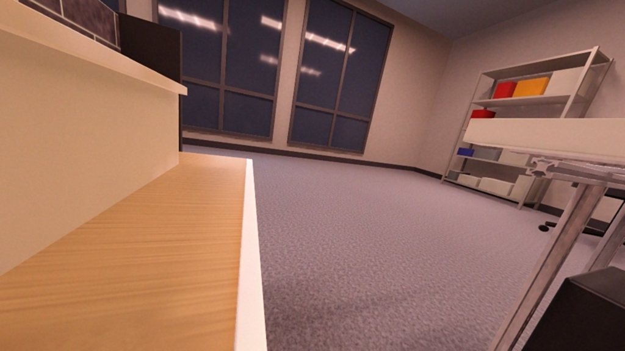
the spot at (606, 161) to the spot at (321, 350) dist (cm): 56.6
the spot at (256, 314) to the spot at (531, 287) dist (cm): 47.1
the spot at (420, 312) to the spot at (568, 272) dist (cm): 112.6
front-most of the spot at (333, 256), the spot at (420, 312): spot at (420, 312)
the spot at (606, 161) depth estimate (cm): 13.9
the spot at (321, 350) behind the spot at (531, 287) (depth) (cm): 13.2
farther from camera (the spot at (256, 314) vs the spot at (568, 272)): spot at (568, 272)
